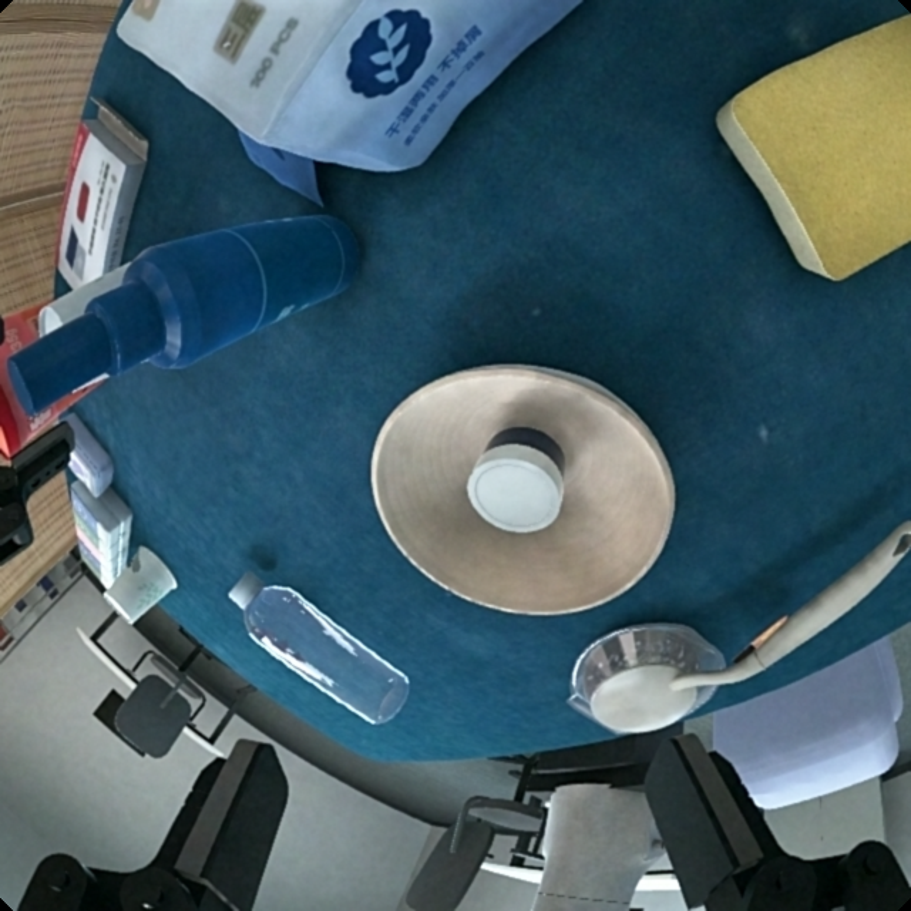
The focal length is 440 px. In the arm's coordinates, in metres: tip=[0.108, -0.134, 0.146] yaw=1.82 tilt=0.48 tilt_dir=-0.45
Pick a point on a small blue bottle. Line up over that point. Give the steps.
Small blue bottle: pixel (265, 278)
Going straight down, the gripper lands at: (550, 489)
Offset right in the image ≈ -0.098 m
Offset up in the image ≈ 0.081 m
Image right, in the arm's axes = (cos(yaw), sin(yaw)) = (cos(1.82), sin(1.82)) = (-0.247, 0.969)
Image up, in the arm's axes = (-sin(yaw), cos(yaw)) = (-0.969, -0.247)
Move = offset right × image right + offset up × image up = -0.098 × (-0.247, 0.969) + 0.081 × (-0.969, -0.247) = (-0.054, -0.115) m
Goal = tip + move = (0.108, -0.134) + (-0.054, -0.115) = (0.054, -0.249) m
Distance to move = √((-0.054)² + (-0.115)²) = 0.127 m
Lined up before the move (within 0.02 m)? 0.127 ≥ 0.02, so no
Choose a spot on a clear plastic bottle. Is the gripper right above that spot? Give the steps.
Clear plastic bottle: pixel (339, 675)
Going straight down, the gripper lands at: (550, 489)
Offset right in the image ≈ -0.139 m
Offset up in the image ≈ -0.232 m
Image right, in the arm's axes = (cos(yaw), sin(yaw)) = (cos(1.82), sin(1.82)) = (-0.247, 0.969)
Image up, in the arm's axes = (-sin(yaw), cos(yaw)) = (-0.969, -0.247)
Move = offset right × image right + offset up × image up = -0.139 × (-0.247, 0.969) + (-0.232) × (-0.969, -0.247) = (0.259, -0.077) m
Goal = tip + move = (0.108, -0.134) + (0.259, -0.077) = (0.367, -0.211) m
Distance to move = √(0.259² + (-0.077)²) = 0.270 m
Lined up (within 0.02 m)? 0.270 ≥ 0.02, so no
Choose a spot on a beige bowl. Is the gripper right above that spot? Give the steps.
Beige bowl: pixel (607, 541)
Going straight down, the gripper lands at: (550, 489)
Offset right in the image ≈ 0.029 m
Offset up in the image ≈ -0.032 m
Image right, in the arm's axes = (cos(yaw), sin(yaw)) = (cos(1.82), sin(1.82)) = (-0.247, 0.969)
Image up, in the arm's axes = (-sin(yaw), cos(yaw)) = (-0.969, -0.247)
Move = offset right × image right + offset up × image up = 0.029 × (-0.247, 0.969) + (-0.032) × (-0.969, -0.247) = (0.024, 0.036) m
Goal = tip + move = (0.108, -0.134) + (0.024, 0.036) = (0.132, -0.098) m
Distance to move = √(0.024² + 0.036²) = 0.043 m
Lined up (within 0.02 m)? 0.043 ≥ 0.02, so no
